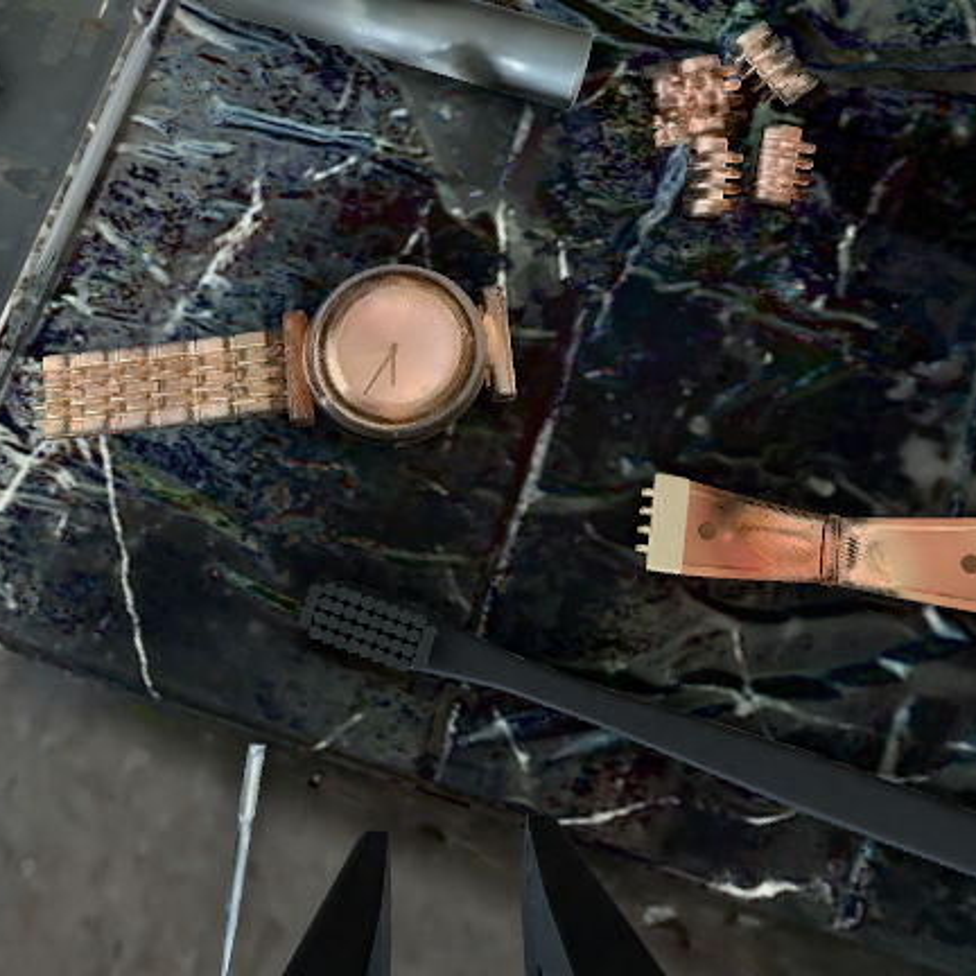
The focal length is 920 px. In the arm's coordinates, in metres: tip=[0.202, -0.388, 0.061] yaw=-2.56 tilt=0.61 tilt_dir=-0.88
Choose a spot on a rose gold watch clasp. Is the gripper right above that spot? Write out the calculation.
Rose gold watch clasp: pixel (737, 525)
Going straight down, the gripper lands at: (480, 762)
Offset right in the image ≈ 0.056 m
Offset up in the image ≈ 0.051 m
Image right, in the arm's axes = (cos(yaw), sin(yaw)) = (cos(-2.56), sin(-2.56)) = (-0.836, -0.549)
Image up, in the arm's axes = (-sin(yaw), cos(yaw)) = (0.549, -0.836)
Move = offset right * image right + offset up * image up = 0.056 * (-0.836, -0.549) + 0.051 * (0.549, -0.836) = (-0.019, -0.073) m
Target = tip + move = (0.202, -0.388) + (-0.019, -0.073) = (0.183, -0.461) m
Length of the move = sqrt((-0.019)^2 + (-0.073)^2) = 0.075 m
Lined up (within 0.02 m)? 0.075 >= 0.02, so no
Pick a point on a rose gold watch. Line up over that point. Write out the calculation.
Rose gold watch: pixel (371, 342)
Going straight down, the gripper lands at: (480, 762)
Offset right in the image ≈ -0.024 m
Offset up in the image ≈ 0.093 m
Image right, in the arm's axes = (cos(yaw), sin(yaw)) = (cos(-2.56), sin(-2.56)) = (-0.836, -0.549)
Image up, in the arm's axes = (-sin(yaw), cos(yaw)) = (0.549, -0.836)
Move = offset right * image right + offset up * image up = -0.024 * (-0.836, -0.549) + 0.093 * (0.549, -0.836) = (0.071, -0.065) m
Target = tip + move = (0.202, -0.388) + (0.071, -0.065) = (0.273, -0.453) m
Length of the move = sqrt(0.071^2 + (-0.065)^2) = 0.096 m
Lined up before moving (within 0.02 m)? 0.096 >= 0.02, so no
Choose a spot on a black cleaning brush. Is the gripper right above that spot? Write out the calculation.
Black cleaning brush: pixel (900, 821)
Going straight down, the gripper lands at: (480, 762)
Offset right in the image ≈ 0.084 m
Offset up in the image ≈ -0.010 m
Image right, in the arm's axes = (cos(yaw), sin(yaw)) = (cos(-2.56), sin(-2.56)) = (-0.836, -0.549)
Image up, in the arm's axes = (-sin(yaw), cos(yaw)) = (0.549, -0.836)
Move = offset right * image right + offset up * image up = 0.084 * (-0.836, -0.549) + (-0.010) * (0.549, -0.836) = (-0.076, -0.038) m
Target = tip + move = (0.202, -0.388) + (-0.076, -0.038) = (0.126, -0.426) m
Length of the move = sqrt((-0.076)^2 + (-0.038)^2) = 0.085 m
Lined up (within 0.02 m)? 0.085 >= 0.02, so no
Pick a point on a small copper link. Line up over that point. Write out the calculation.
Small copper link: pixel (767, 190)
Going straight down, the gripper lands at: (480, 762)
Offset right in the image ≈ 0.067 m
Offset up in the image ≈ 0.128 m
Image right, in the arm's axes = (cos(yaw), sin(yaw)) = (cos(-2.56), sin(-2.56)) = (-0.836, -0.549)
Image up, in the arm's axes = (-sin(yaw), cos(yaw)) = (0.549, -0.836)
Move = offset right * image right + offset up * image up = 0.067 * (-0.836, -0.549) + 0.128 * (0.549, -0.836) = (0.014, -0.144) m
Target = tip + move = (0.202, -0.388) + (0.014, -0.144) = (0.216, -0.532) m
Length of the move = sqrt(0.014^2 + (-0.144)^2) = 0.145 m
Lined up before moving (within 0.02 m)? 0.145 >= 0.02, so no
